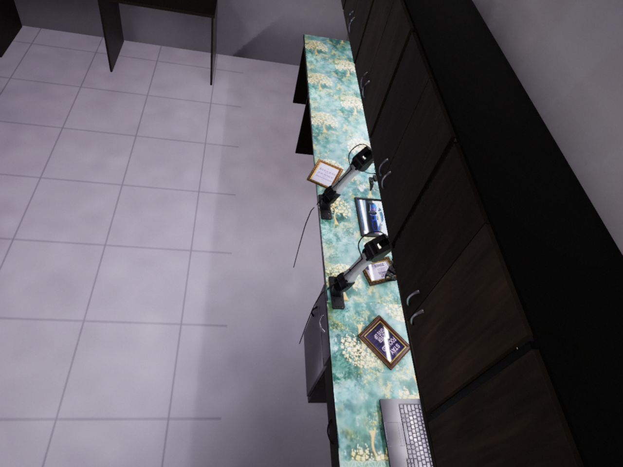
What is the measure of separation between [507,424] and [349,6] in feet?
9.403

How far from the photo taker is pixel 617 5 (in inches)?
53.92

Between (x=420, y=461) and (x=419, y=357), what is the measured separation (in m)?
0.668

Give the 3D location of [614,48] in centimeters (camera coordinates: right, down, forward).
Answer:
(93.5, -57.0, 137.0)

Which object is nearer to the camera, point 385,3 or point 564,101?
point 564,101

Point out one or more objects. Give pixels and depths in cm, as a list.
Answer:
- dark cabinet door [317, 364]: 253.1 cm

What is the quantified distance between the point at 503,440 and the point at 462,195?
2.290ft

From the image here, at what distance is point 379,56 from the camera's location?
2.323m

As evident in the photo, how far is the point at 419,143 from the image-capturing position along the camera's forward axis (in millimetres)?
1742

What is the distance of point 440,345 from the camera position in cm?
146.2

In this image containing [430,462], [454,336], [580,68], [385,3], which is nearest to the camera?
[454,336]

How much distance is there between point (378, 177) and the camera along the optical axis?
7.225ft

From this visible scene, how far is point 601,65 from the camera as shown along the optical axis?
4.636ft

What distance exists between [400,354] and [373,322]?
0.215 metres

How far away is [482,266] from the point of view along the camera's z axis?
1257mm

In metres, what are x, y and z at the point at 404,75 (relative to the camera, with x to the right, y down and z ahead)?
(0.409, -0.700, 1.960)

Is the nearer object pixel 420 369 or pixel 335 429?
pixel 420 369

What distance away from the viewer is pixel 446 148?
1531mm
